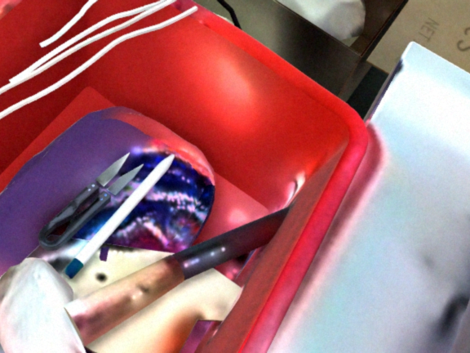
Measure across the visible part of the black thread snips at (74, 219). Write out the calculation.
True size ≈ 2.0 cm
Edge pixels: (64, 208), (81, 227)
Size in the image = √((81 − 64)² + (227 − 208)²) = 25 px
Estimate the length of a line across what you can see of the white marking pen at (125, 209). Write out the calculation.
True size ≈ 13.9 cm
Edge pixels: (65, 277), (174, 155)
Size in the image = √((174 − 65)² + (277 − 155)²) = 164 px
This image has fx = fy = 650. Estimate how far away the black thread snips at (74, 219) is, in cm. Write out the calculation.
Depth = focal length × true size ÷ size in the image = 650 × 2.0 ÷ 25 = 52.0 cm
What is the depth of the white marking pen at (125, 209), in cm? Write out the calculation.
Depth = focal length × true size ÷ size in the image = 650 × 13.9 ÷ 164 = 55.1 cm
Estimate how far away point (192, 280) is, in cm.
51.9
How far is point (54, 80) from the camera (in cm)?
57.1
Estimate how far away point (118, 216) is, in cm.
52.1
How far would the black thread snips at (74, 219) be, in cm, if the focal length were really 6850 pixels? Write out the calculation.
Depth = focal length × true size ÷ size in the image = 6850 × 2.0 ÷ 25 = 548.0 cm
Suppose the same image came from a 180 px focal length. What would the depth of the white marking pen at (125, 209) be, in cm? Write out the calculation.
Depth = focal length × true size ÷ size in the image = 180 × 13.9 ÷ 164 = 15.3 cm
